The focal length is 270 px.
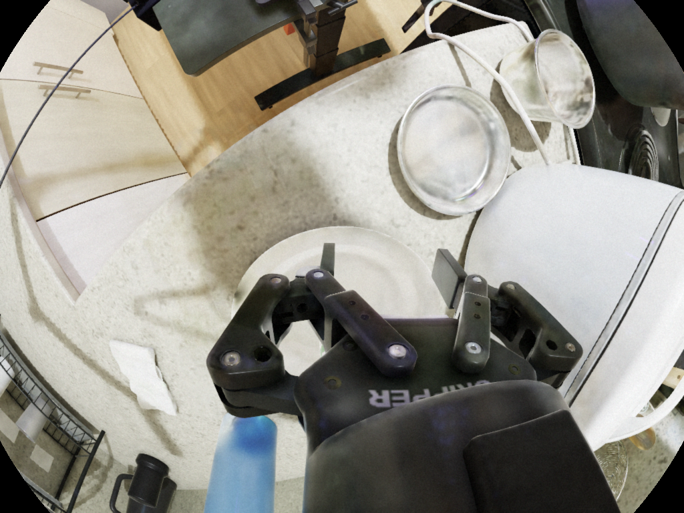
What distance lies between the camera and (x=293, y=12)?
24.8 centimetres

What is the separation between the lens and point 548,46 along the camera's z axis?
165mm

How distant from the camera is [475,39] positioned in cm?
20.4

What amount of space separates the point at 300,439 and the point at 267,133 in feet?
1.63

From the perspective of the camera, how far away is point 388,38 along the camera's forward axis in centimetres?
90.4

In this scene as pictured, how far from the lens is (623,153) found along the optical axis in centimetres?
22.9

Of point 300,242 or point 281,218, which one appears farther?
point 281,218

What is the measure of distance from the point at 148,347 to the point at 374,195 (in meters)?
0.38

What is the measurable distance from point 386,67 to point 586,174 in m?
0.21

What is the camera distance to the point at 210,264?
273 millimetres

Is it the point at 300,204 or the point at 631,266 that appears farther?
the point at 300,204

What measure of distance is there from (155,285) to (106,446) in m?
0.77

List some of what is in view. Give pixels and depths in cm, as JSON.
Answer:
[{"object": "black dish rack", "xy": [101, 437], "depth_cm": 38.5}, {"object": "silver metal bowl", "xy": [445, 173], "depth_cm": 26.1}, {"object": "paper towel", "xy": [149, 385], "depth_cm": 32.3}, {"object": "black container", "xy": [151, 473], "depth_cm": 40.6}]

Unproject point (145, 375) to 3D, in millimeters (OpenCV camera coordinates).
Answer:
(-312, 188, 315)

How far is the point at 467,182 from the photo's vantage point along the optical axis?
267 millimetres

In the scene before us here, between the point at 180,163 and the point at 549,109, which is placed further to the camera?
the point at 180,163

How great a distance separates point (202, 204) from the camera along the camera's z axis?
24.8 cm

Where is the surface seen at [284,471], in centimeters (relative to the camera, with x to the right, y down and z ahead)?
(-13.6, 50.5, 47.8)
